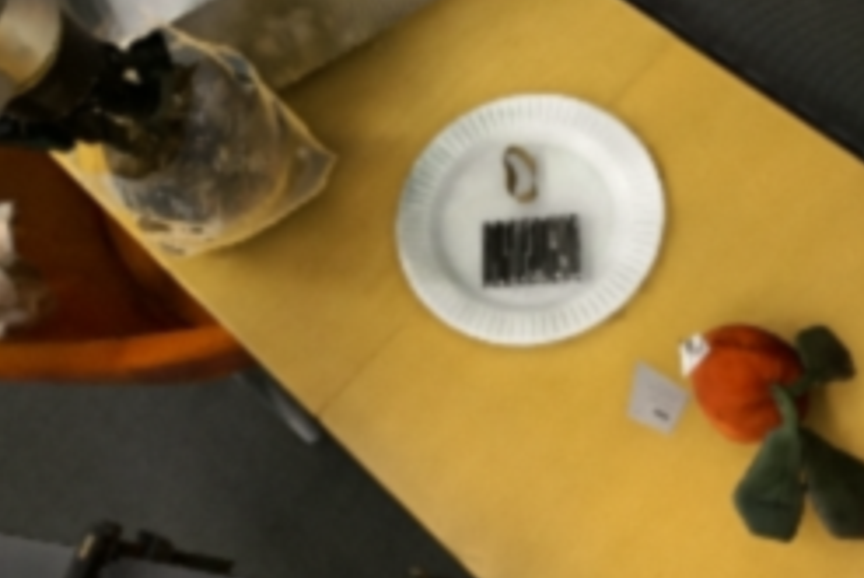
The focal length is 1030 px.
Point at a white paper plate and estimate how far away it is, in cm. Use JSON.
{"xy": [627, 236], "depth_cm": 84.4}
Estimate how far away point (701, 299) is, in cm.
82.6
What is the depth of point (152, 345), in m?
1.010
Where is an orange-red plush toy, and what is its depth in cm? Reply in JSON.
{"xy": [746, 362], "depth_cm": 72.9}
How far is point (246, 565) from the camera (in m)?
1.573
